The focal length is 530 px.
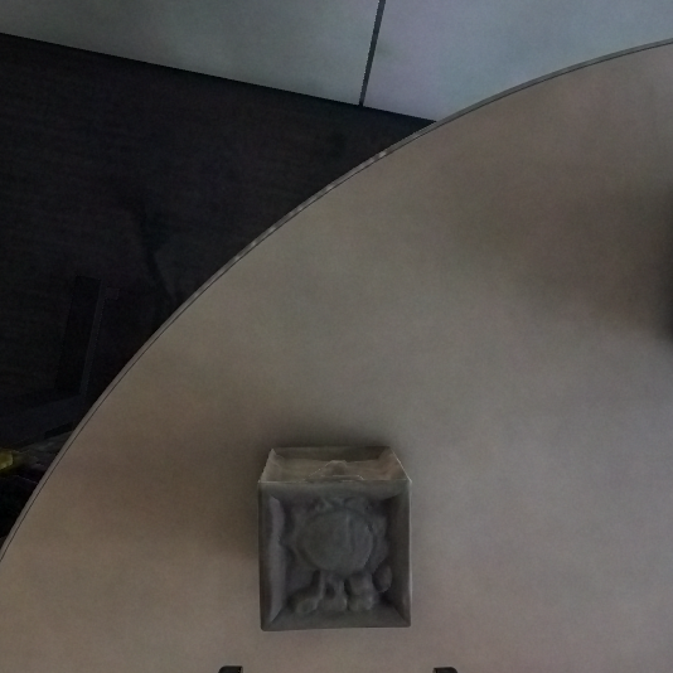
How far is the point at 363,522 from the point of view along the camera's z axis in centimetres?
19.1

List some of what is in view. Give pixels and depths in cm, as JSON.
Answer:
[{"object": "gray block", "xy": [329, 492], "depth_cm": 18.7}]

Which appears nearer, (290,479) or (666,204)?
(290,479)

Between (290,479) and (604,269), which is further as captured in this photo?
(604,269)

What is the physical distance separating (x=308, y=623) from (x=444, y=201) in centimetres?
18.1

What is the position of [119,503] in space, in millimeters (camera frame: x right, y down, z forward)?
(-99, 76, 238)

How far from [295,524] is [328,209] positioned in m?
0.135

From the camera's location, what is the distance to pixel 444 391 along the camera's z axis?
0.243m

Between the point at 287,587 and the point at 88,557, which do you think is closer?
the point at 287,587

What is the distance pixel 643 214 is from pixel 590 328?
0.186 feet

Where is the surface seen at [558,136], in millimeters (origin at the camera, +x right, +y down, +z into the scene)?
(100, -90, 244)

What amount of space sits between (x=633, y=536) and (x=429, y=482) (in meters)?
0.099

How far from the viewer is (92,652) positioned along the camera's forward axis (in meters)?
0.238

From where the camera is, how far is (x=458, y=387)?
0.244 m

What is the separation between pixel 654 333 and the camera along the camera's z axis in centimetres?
24.7

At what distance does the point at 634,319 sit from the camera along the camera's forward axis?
24.7 cm

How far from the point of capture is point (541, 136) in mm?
243

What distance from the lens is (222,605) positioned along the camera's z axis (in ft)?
0.789
